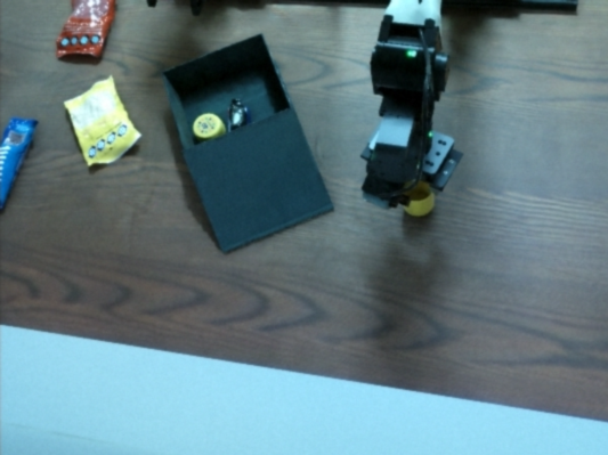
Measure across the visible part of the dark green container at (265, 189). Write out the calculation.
True size ≈ 20.1 cm
Opposite edges: (187, 164), (298, 119)
Size in the image = sqrt((298 - 187)^2 + (164 - 119)^2) = 120 px
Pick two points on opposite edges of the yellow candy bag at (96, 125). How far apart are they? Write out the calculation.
True size ≈ 9.8 cm
Opposite edges: (77, 135), (125, 111)
Size in the image = sqrt((125 - 77)^2 + (135 - 111)^2) = 54 px
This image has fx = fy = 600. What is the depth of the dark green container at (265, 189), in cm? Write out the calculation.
Depth = focal length * true size / size in the image = 600 * 20.1 / 120 = 100.5 cm
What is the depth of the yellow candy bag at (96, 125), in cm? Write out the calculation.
Depth = focal length * true size / size in the image = 600 * 9.8 / 54 = 108.9 cm
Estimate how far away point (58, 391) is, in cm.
56.3
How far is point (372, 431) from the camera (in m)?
0.513
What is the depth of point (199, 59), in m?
1.093
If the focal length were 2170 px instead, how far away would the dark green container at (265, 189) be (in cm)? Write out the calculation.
Depth = focal length * true size / size in the image = 2170 * 20.1 / 120 = 363.5 cm
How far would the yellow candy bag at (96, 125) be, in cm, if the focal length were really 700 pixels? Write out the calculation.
Depth = focal length * true size / size in the image = 700 * 9.8 / 54 = 127.0 cm
